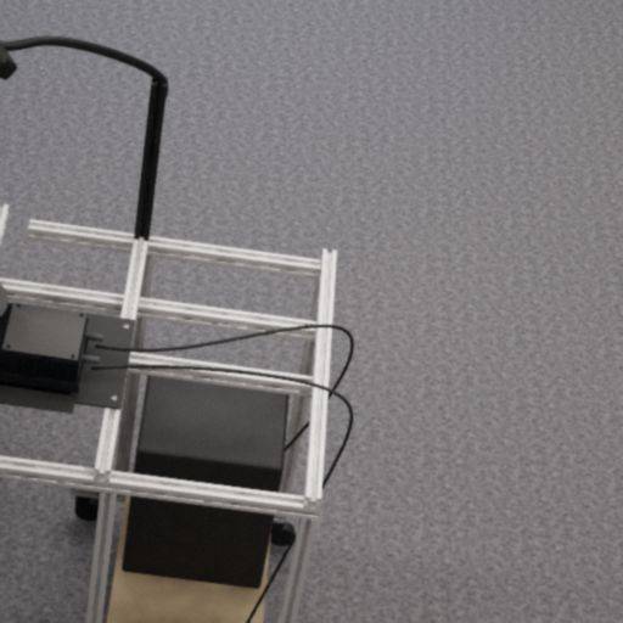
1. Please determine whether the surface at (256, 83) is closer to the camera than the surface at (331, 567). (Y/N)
N
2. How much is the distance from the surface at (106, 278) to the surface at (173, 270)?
12 cm
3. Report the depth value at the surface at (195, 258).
287 cm
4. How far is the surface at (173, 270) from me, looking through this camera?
370 cm
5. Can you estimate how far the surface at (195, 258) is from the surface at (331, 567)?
63 cm
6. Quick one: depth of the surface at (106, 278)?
366 cm
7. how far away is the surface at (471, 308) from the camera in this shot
373 cm
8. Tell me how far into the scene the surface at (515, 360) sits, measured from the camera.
365 cm
